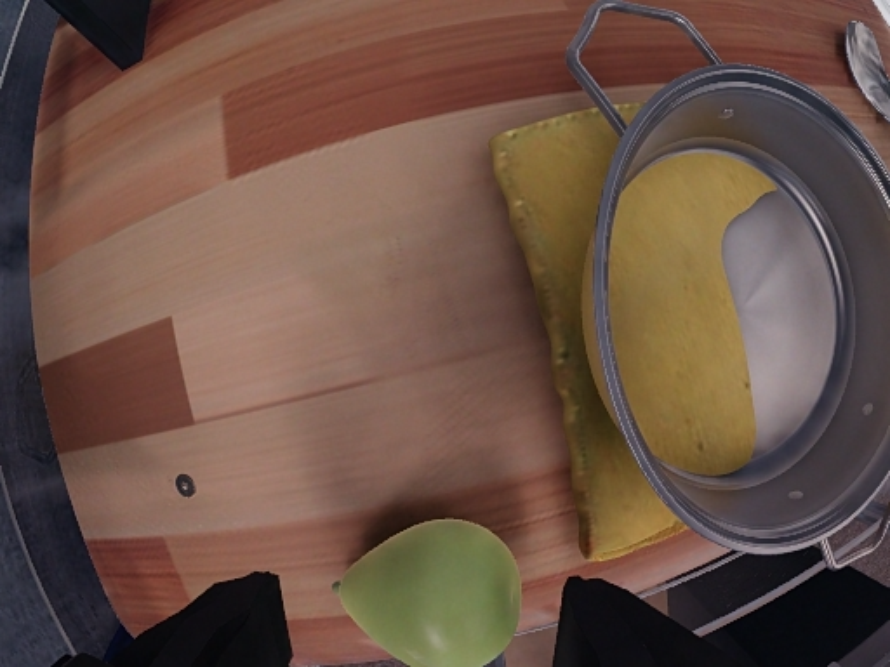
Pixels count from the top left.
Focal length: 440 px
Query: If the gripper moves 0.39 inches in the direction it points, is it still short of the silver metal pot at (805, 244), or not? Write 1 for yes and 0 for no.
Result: 1
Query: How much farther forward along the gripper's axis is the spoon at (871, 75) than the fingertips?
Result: 1.1 inches
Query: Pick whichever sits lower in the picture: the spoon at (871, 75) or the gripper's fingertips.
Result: the gripper's fingertips
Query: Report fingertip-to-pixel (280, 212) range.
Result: 3.8 inches
